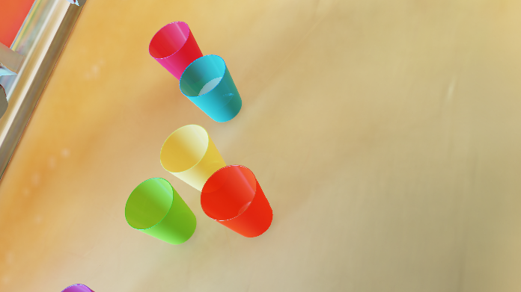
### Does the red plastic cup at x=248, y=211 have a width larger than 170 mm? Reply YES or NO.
NO

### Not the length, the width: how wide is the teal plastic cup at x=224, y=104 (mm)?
69 mm

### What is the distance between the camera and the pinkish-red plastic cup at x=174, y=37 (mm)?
837 mm

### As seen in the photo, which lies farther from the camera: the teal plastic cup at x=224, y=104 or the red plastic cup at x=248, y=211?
the teal plastic cup

